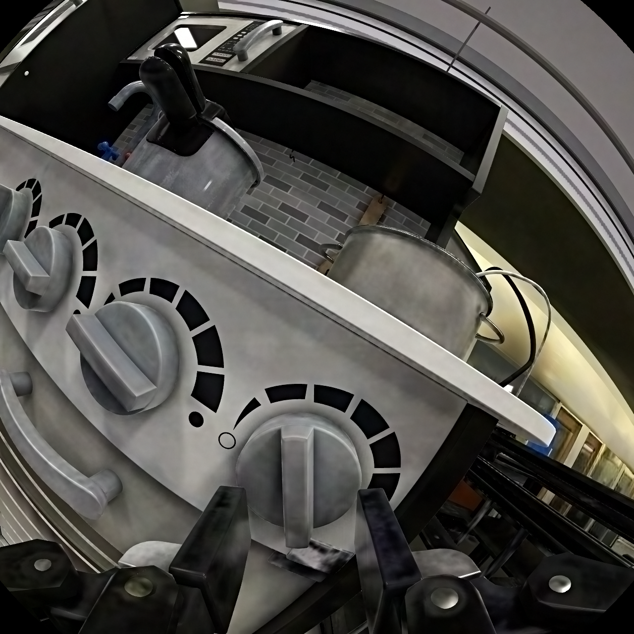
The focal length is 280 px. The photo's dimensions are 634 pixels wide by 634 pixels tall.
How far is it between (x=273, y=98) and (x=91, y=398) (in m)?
0.353

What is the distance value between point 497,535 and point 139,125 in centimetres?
89.2

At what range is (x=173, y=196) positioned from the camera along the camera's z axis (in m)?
0.078

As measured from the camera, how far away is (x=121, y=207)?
95 millimetres

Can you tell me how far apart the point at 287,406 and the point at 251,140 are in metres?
0.427

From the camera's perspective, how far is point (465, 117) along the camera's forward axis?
30.3 cm

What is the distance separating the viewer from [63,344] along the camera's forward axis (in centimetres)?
9.1

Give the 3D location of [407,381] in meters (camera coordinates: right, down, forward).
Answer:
(0.030, 0.022, 0.090)

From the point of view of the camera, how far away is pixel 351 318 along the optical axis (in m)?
0.076

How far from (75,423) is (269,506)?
10.5cm

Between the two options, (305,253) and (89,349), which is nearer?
(89,349)

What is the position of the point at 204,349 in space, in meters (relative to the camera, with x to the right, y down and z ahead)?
(-0.038, 0.011, 0.091)

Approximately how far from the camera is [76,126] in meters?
0.279

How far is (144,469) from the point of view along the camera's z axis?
0.290ft

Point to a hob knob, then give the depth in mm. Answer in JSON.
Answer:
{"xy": [283, 467], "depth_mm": 66}

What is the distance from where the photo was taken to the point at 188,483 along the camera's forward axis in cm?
8.8

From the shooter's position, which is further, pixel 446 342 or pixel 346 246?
pixel 346 246

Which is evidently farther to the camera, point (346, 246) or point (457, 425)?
point (346, 246)
